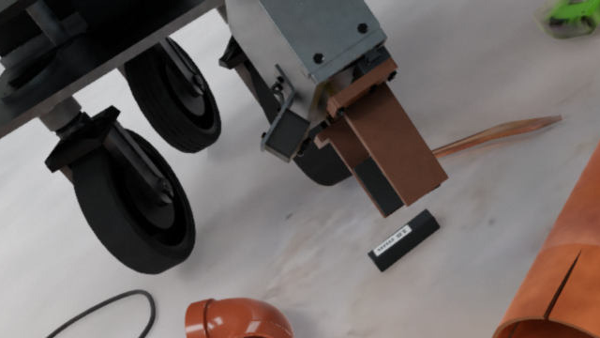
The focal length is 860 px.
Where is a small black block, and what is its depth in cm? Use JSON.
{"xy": [411, 232], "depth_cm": 86.5}
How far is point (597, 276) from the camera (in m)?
0.547
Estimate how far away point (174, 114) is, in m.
1.244
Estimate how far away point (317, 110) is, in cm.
48.7
